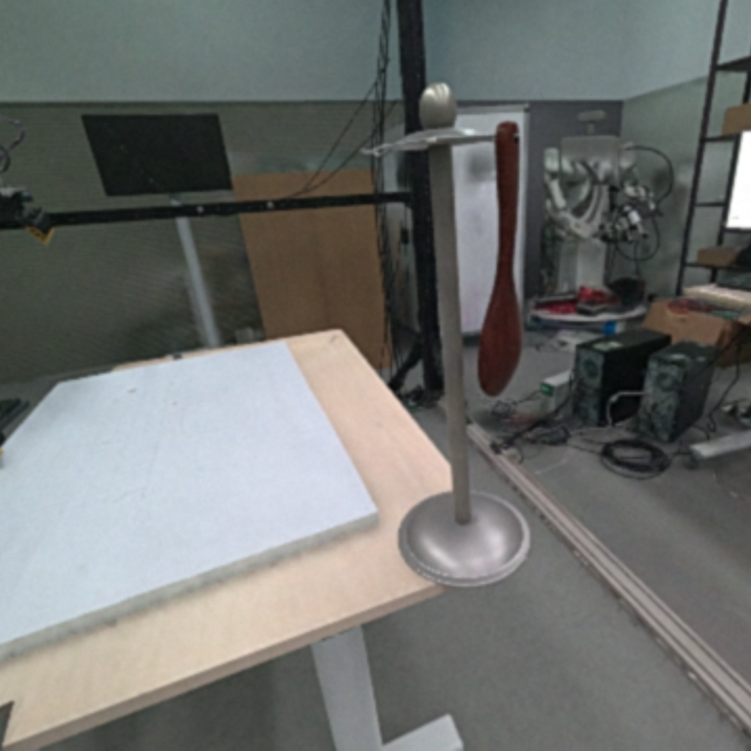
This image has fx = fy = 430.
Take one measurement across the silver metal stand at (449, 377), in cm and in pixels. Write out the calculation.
Actual size ≈ 44.2 cm
Endpoints: (423, 94), (469, 588)
Apparent size = sqrt((469 - 423)^2 + (588 - 94)^2) = 496 px
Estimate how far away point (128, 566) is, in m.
0.456
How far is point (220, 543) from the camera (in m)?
0.479
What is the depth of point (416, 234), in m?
1.900
